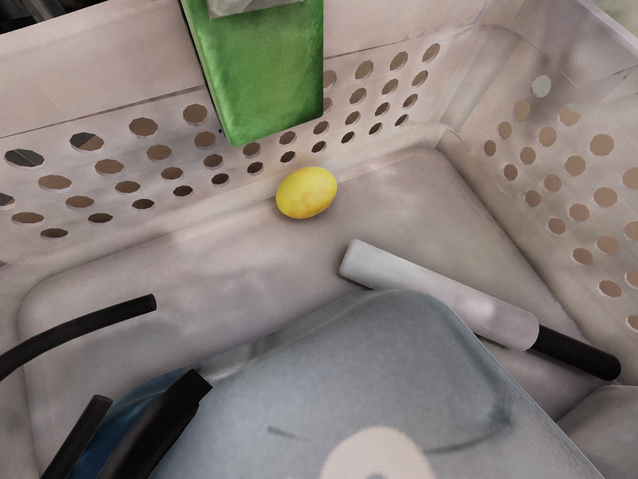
Input: Can you measure point (400, 437) to the small yellow ovoid near (316, 187) in centimetres? Return JSON.
Output: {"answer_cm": 7.8}
Input: Let me know the depth of point (359, 249). (Unit: centimetres) Return JSON.
Output: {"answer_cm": 10.8}
Input: Please tell me whether point (301, 129) or point (400, 437) is farther from the camera. Return JSON.
Output: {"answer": "point (301, 129)"}
Input: Of the small yellow ovoid near (316, 187) and point (119, 119), which one is farther from the camera? Return JSON.
Output: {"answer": "small yellow ovoid near (316, 187)"}
Input: What distance separates the black-tipped white marker near (603, 364) from the camera in centimetres? Return JSON.
Output: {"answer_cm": 10.4}
Input: So how far is the black-tipped white marker near (603, 364) from point (336, 47) in centimetres? Return JSON.
Output: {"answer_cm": 13.7}
Input: Please estimate how far point (359, 249) lies from point (301, 129). (Unit: centimetres) Return JSON.
Output: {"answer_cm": 4.8}
Input: Distance of point (336, 47) from camera < 5 cm? Return JSON.
Output: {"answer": false}
